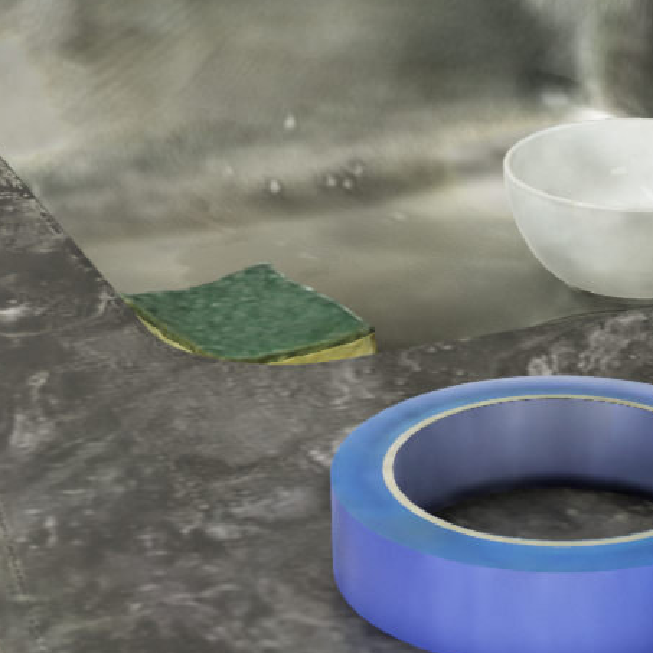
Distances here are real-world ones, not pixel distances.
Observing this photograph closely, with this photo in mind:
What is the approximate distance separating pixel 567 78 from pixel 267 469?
69.0 centimetres

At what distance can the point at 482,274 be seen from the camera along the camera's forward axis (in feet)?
4.038

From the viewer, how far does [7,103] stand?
1.276 meters

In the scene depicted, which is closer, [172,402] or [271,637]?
[271,637]

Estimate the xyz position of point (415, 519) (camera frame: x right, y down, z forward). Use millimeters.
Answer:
(20, 43, 623)

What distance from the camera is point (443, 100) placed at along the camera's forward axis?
1350 mm

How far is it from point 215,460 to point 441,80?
659mm

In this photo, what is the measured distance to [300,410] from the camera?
739 millimetres

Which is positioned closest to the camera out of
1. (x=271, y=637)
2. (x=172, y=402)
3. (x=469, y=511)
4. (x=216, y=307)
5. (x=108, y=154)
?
(x=271, y=637)

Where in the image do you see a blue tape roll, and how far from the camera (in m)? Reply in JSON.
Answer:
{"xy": [391, 568], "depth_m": 0.617}

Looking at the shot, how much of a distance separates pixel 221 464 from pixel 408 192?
63.0 centimetres

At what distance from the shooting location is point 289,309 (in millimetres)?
1153

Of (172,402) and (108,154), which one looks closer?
(172,402)

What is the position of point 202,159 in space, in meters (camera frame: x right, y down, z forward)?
(-0.057, -0.077, 1.313)

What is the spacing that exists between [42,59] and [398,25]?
0.564 feet

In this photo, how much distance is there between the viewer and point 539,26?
1.357 metres

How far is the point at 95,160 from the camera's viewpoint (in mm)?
1297

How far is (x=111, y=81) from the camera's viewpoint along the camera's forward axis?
1290 millimetres
